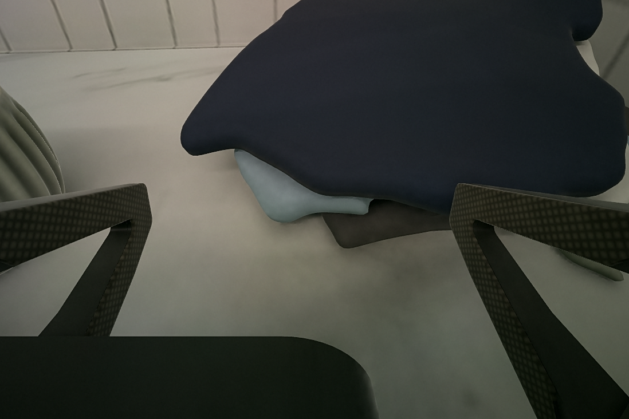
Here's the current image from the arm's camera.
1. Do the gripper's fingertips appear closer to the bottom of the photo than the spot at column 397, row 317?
No.
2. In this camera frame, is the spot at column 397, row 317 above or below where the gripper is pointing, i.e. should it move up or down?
In the picture, down.
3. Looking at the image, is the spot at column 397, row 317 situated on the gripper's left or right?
For the spot at column 397, row 317, it's right.
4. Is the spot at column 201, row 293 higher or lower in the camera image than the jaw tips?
In the camera image, the spot at column 201, row 293 appears lower than the jaw tips.
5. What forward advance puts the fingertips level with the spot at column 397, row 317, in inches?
Estimated 1.1 inches.
